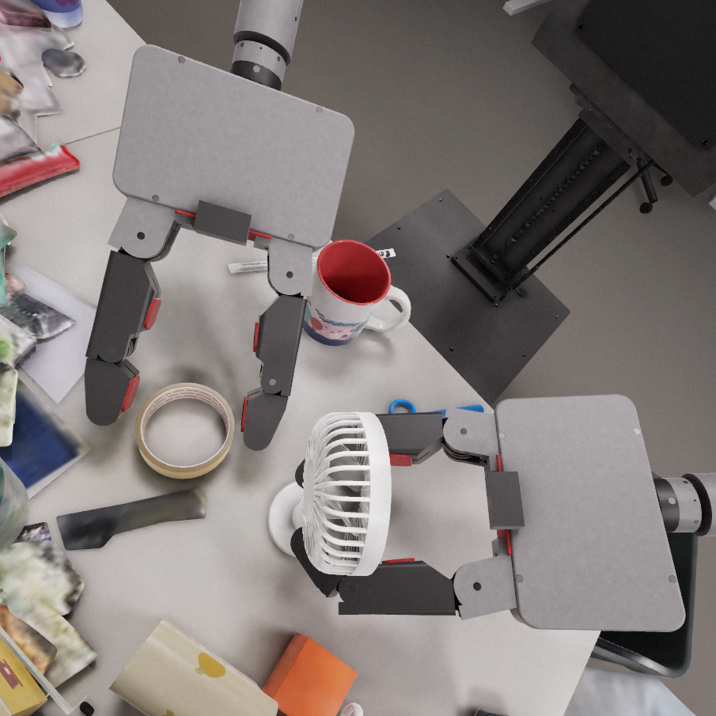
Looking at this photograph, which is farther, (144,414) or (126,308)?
(144,414)

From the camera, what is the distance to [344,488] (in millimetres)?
299

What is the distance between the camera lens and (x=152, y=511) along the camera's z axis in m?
0.416

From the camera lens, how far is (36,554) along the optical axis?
371mm

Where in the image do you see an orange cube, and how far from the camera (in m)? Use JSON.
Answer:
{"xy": [300, 681], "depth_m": 0.357}

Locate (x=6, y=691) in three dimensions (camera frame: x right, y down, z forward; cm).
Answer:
(-21.1, 20.0, 27.5)

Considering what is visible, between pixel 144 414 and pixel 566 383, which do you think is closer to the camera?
pixel 144 414

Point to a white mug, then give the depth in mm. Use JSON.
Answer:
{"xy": [345, 293], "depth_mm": 580}

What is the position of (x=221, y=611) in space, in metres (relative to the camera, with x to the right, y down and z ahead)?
(-0.119, 0.222, 0.402)

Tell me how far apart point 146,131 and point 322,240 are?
0.514 feet

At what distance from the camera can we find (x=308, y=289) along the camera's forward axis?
414mm

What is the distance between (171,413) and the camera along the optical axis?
1.510 feet

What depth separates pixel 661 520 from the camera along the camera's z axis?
345 millimetres

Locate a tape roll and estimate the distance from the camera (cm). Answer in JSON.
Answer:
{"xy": [158, 399], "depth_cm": 43.9}

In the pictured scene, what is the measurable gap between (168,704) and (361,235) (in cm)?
165.3

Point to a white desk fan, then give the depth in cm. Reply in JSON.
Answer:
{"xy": [359, 500], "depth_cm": 26.6}

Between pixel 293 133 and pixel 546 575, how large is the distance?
399 mm

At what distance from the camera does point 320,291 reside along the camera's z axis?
48.0 centimetres

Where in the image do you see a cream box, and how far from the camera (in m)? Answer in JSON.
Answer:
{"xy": [204, 702], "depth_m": 0.282}

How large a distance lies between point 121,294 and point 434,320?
886 mm

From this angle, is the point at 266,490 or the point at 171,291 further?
the point at 171,291

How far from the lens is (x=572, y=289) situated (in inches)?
80.70
